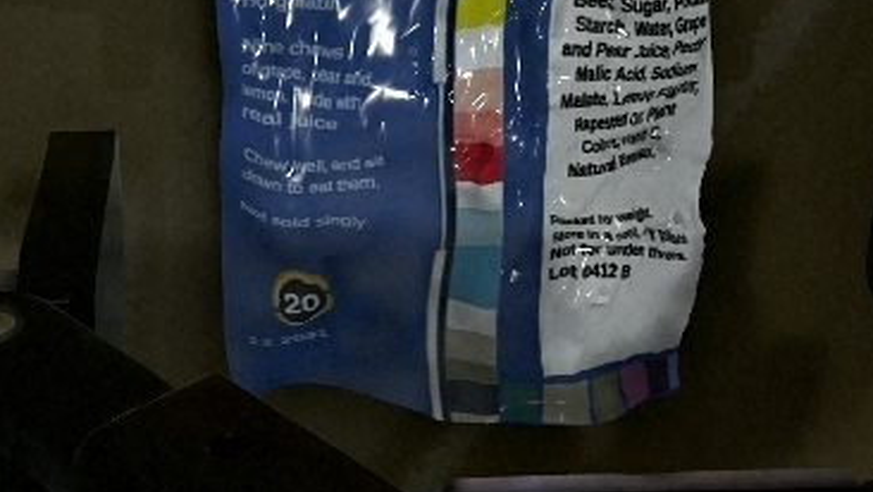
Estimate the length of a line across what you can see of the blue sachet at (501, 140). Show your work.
Actual size ≈ 6.3 cm
Edges: (219, 148), (710, 135)
Size in the image = √((710 − 219)² + (148 − 135)²) = 491 px
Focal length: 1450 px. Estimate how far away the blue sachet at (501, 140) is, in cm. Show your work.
Distance = focal length × actual size / size in the image = 1450 × 6.3 / 491 = 18.6 cm
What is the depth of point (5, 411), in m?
0.104
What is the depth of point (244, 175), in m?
0.184
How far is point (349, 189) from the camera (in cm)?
18.3
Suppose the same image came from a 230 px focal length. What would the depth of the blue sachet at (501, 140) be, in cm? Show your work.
Distance = focal length × actual size / size in the image = 230 × 6.3 / 491 = 3.0 cm
